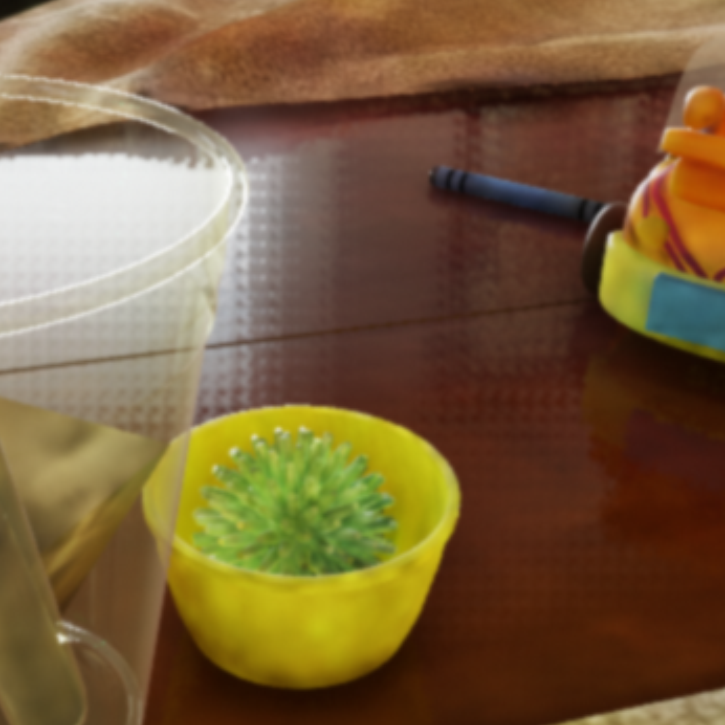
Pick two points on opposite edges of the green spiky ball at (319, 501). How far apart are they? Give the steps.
True size ≈ 3.4 cm
Endpoints: (209, 501), (393, 501)
Size in the image = 393 - 209 = 184 px
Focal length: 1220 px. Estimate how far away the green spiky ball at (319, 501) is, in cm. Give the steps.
Depth = focal length * true size / size in the image = 1220 * 3.4 / 184 = 22.5 cm
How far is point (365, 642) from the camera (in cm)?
22.0
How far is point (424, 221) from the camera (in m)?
0.43
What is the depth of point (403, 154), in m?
0.49
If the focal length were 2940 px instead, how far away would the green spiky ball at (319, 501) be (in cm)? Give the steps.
Depth = focal length * true size / size in the image = 2940 * 3.4 / 184 = 54.3 cm
